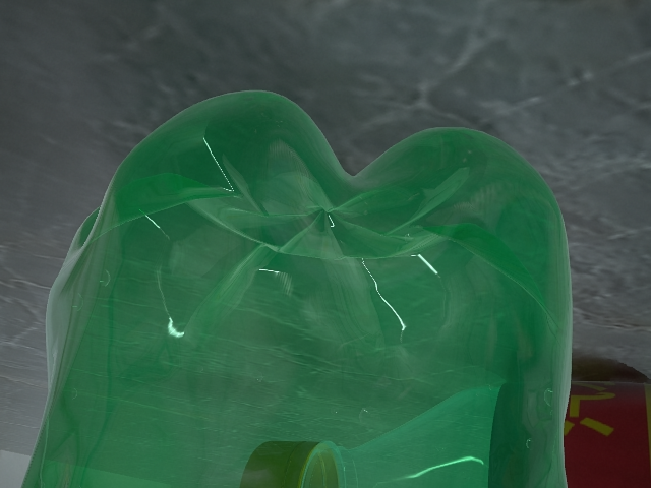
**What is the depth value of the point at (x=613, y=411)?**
6.2 inches.

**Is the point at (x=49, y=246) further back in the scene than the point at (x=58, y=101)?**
Yes.

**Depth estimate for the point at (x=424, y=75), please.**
3.1 inches.

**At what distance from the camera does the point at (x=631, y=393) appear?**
6.4 inches.

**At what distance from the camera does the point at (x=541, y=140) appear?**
3.5 inches.

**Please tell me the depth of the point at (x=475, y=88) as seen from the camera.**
3.2 inches.

